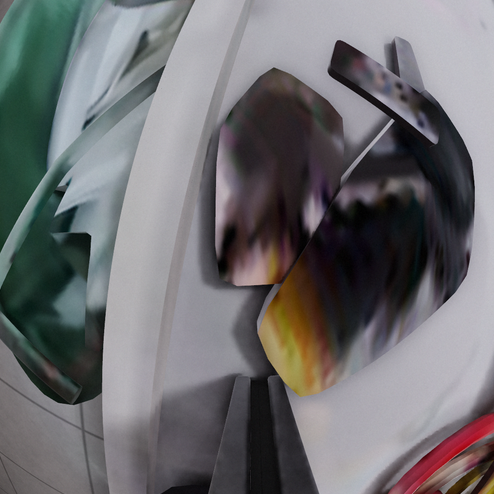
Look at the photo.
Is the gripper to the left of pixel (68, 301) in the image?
No
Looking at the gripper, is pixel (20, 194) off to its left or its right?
left
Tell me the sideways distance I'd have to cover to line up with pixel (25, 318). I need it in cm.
left 13.9
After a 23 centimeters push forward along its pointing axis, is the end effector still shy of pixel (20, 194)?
No
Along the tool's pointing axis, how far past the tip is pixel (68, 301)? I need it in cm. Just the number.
8.7
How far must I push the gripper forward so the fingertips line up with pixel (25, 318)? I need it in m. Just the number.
0.047
